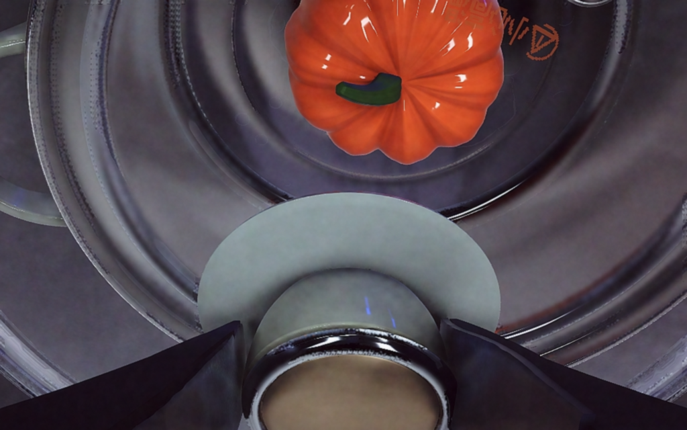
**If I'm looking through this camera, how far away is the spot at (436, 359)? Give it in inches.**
It's 5.3 in away.

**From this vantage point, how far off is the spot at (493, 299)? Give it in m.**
The camera is 0.162 m from the spot at (493, 299).

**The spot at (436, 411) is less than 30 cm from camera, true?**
yes

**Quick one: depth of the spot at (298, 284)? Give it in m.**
I'd say 0.151 m.

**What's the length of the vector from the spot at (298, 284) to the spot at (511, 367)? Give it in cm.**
My estimate is 5.4 cm.

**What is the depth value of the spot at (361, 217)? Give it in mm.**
It's about 148 mm away.

